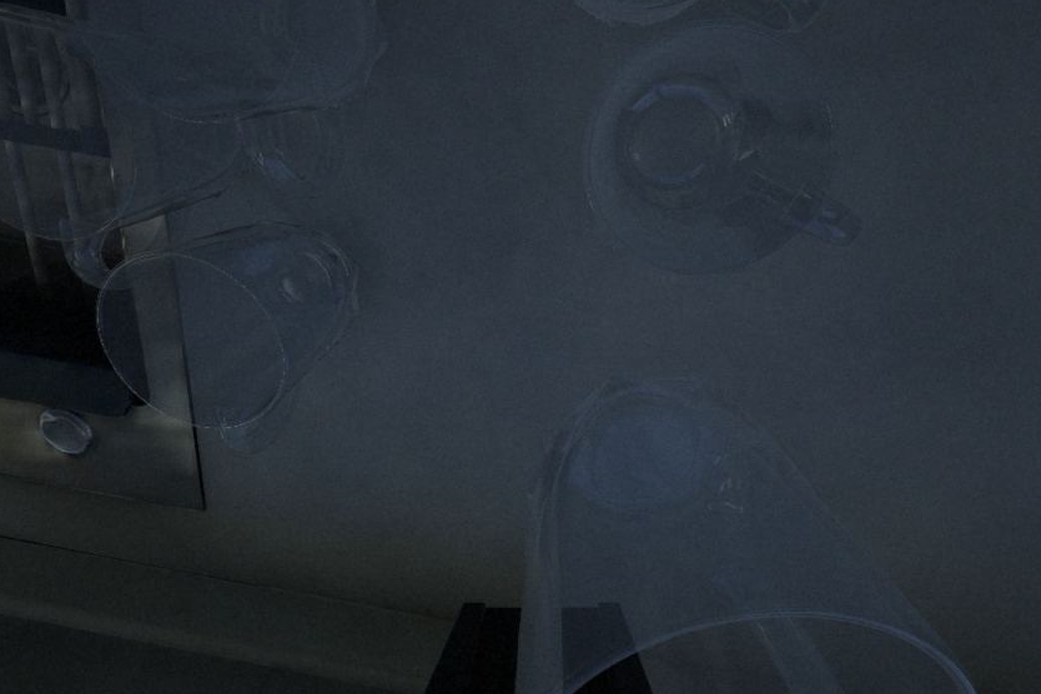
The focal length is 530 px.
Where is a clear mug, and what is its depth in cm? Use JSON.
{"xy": [265, 330], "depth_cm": 27.1}
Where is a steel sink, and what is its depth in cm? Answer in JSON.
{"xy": [8, 447], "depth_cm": 34.4}
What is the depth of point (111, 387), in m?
0.315
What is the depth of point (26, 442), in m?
0.341
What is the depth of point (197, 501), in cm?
34.5
